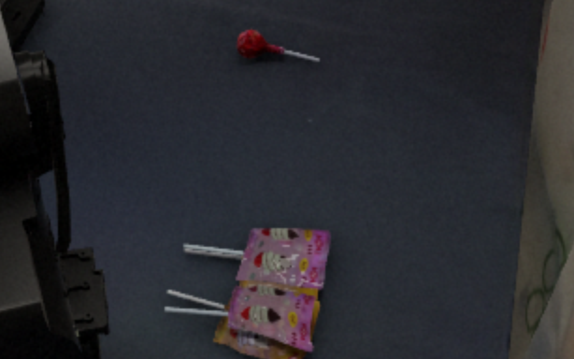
Prompt: depth of the pink wrapped flat lollipop at column 292, row 313
(in m)
Response: 0.610 m

Prompt: Estimate the distance between the camera and the red round lollipop at column 245, row 40. (in m)
Response: 0.810 m

Prompt: How far from the yellow wrapped flat lollipop at column 234, row 339 is the pink wrapped flat lollipop at column 292, row 313, in m?
Response: 0.045 m

Prompt: Determine the distance from the point at column 410, row 354 to the point at column 373, row 161. (in m)
Response: 0.189 m

